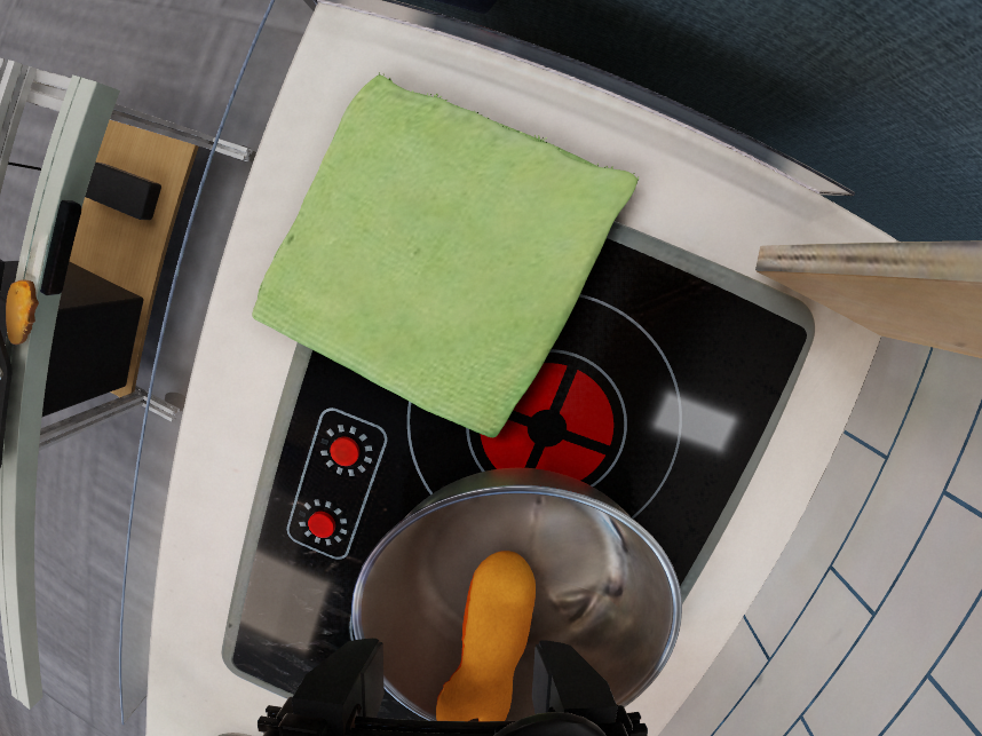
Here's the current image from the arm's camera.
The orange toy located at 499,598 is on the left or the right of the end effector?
right
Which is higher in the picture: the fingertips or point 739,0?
point 739,0
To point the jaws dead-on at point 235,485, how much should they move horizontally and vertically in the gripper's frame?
left 4 in; up 2 in
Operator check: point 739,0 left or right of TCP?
right
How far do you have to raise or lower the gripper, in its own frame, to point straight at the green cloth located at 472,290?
up 5 in
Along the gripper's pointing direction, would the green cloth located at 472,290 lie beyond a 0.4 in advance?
yes
